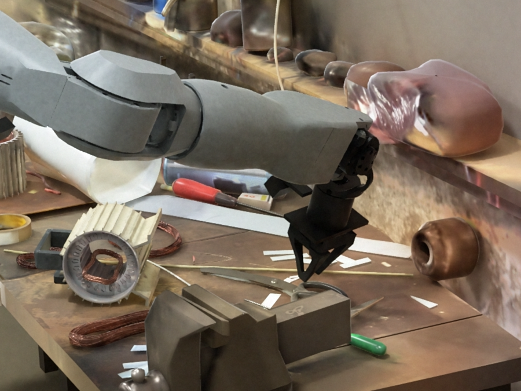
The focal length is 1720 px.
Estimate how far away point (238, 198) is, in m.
2.789
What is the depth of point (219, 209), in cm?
275.6
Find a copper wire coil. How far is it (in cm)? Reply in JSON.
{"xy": [103, 338], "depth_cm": 225.8}
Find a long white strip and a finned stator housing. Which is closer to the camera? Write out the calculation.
Long white strip: pixel (172, 207), depth ≈ 278.0 cm
Finned stator housing: pixel (107, 288), depth ≈ 240.7 cm
Comparison: 240.7 < 278.0
Closer to the camera: finned stator housing
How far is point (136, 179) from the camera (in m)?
2.863
